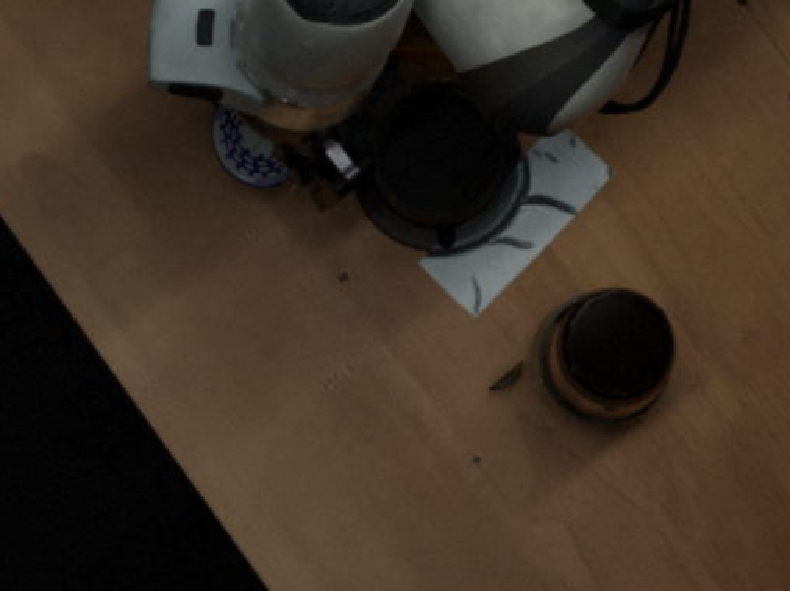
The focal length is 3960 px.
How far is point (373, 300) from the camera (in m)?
2.433
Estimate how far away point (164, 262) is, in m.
2.434
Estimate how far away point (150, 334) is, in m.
2.426
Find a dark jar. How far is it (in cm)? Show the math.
Pixel: (595, 339)
Edge pixels: (557, 328), (667, 378)
Apparent span = √((667 − 557)² + (378 − 328)²) = 121 px
Actual span ≈ 7.1 cm
Distance = focal length × actual span ÷ apparent span = 3960 × 7.1 ÷ 121 = 232.4 cm
